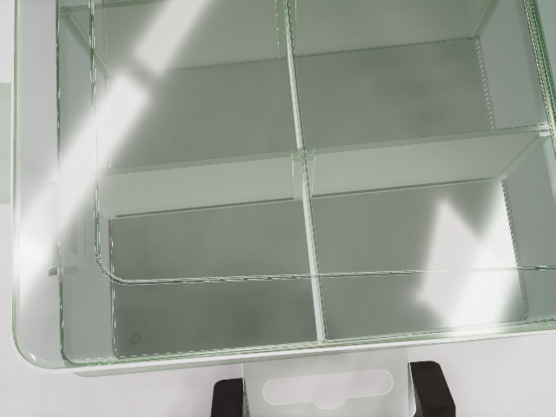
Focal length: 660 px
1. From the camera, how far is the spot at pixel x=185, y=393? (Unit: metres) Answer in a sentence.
From where the picture was taken, the spot at pixel x=185, y=393 is about 0.198 metres away.
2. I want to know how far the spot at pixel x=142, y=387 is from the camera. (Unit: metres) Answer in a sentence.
The distance from the camera to the spot at pixel x=142, y=387 is 0.199 metres.
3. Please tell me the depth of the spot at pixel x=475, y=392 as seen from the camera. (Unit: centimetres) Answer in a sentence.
The depth of the spot at pixel x=475, y=392 is 19.4 centimetres.
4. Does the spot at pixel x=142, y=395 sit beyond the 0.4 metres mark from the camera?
No
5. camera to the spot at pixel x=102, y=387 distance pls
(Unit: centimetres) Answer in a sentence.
The spot at pixel x=102, y=387 sits 20.0 centimetres from the camera.
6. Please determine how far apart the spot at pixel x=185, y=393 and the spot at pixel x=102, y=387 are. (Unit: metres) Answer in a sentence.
A straight line from the spot at pixel x=185, y=393 to the spot at pixel x=102, y=387 would be 0.026 metres long.
